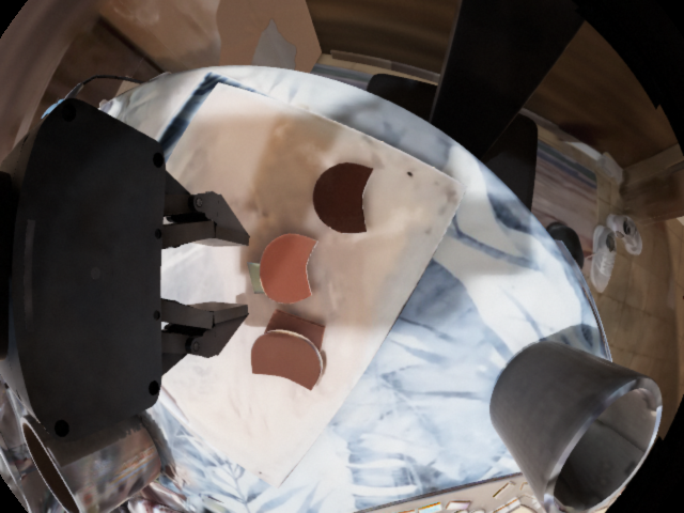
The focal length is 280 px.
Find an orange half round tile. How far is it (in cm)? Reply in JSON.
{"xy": [286, 277], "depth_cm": 17.1}
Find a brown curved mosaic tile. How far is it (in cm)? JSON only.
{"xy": [344, 214], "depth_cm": 17.1}
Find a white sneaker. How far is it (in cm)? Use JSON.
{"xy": [606, 265], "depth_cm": 73.9}
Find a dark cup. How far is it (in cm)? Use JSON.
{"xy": [599, 428], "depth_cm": 10.0}
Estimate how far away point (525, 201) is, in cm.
65.7
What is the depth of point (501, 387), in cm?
14.4
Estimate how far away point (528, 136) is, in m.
0.66
